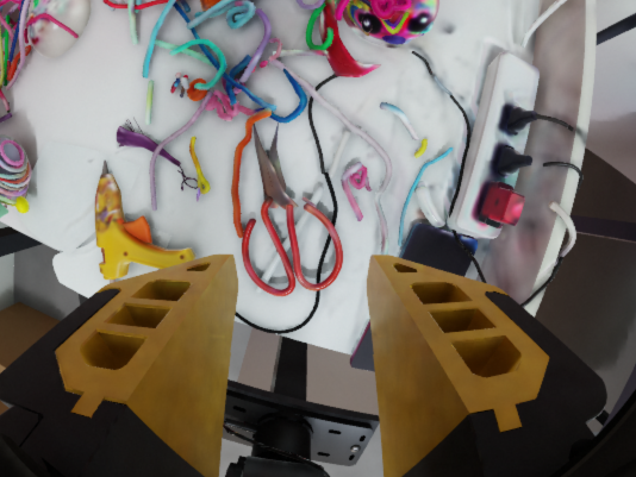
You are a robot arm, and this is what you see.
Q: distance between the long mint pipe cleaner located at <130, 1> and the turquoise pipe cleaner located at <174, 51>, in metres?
approximately 0.087 m

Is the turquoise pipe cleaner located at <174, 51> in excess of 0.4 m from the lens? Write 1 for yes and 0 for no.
0

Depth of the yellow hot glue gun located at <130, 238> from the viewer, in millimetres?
approximately 302 mm

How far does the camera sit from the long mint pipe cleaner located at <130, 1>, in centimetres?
approximately 25.7 cm

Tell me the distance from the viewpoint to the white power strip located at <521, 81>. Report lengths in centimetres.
approximately 27.2 cm

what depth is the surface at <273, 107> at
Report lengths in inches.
approximately 11.3 in

